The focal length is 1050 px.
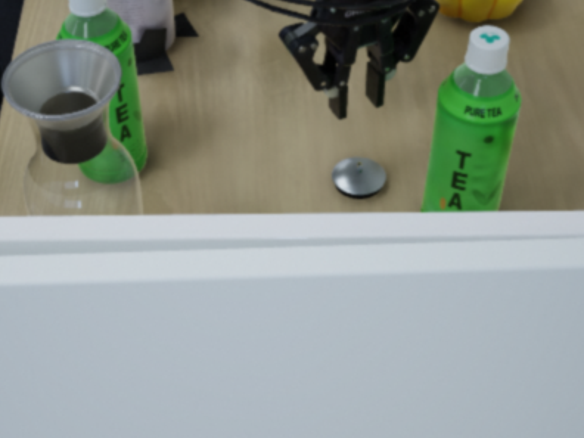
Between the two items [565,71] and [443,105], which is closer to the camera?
[443,105]

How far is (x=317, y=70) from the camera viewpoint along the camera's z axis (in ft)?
2.807

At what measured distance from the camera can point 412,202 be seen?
0.981 m

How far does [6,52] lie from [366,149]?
1642 mm

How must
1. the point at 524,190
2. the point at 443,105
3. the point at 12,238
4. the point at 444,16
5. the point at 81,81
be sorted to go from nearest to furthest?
1. the point at 12,238
2. the point at 81,81
3. the point at 443,105
4. the point at 524,190
5. the point at 444,16

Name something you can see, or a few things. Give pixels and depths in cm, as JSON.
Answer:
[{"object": "small silver lid", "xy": [353, 182], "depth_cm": 98.0}, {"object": "green bottle", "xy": [468, 170], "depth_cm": 86.8}]

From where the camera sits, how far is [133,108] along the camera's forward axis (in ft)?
3.094

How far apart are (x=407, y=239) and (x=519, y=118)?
0.725m

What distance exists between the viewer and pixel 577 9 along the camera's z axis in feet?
3.896

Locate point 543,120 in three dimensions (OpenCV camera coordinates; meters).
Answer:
(0.250, -0.099, 1.060)

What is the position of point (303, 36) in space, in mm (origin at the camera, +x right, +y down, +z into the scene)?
(9, -146, 835)

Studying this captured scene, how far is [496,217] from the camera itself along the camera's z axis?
0.374 meters

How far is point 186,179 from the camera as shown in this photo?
3.277 ft

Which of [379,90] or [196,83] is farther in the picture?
[196,83]

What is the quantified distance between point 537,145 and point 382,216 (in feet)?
2.285

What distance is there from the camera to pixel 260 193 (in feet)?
3.236

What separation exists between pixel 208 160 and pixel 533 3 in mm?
435

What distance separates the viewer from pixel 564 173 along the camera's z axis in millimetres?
1009
